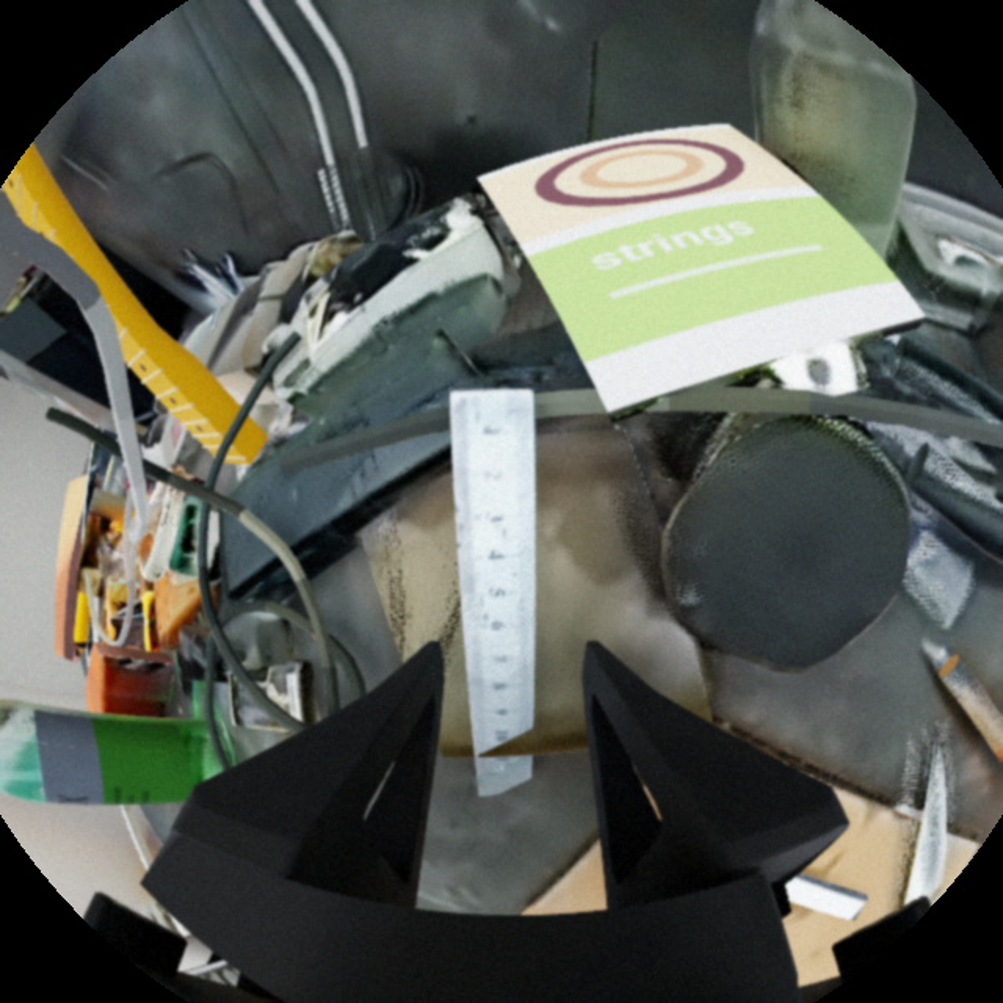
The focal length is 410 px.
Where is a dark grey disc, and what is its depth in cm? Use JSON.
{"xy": [778, 596], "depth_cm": 8.5}
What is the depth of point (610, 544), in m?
0.121
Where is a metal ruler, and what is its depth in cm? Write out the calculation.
Location: (483, 554)
Endpoints: (461, 591), (535, 591)
Span in the image = 535 - 461 = 74 px
True span ≈ 1.9 cm
Distance = focal length × true span / span in the image = 410 × 1.9 / 74 = 10.5 cm
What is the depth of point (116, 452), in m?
0.110
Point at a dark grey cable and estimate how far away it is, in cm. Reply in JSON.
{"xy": [886, 409], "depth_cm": 6.6}
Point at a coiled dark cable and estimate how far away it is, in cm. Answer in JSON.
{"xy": [221, 502], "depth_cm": 13.5}
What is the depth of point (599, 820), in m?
0.074
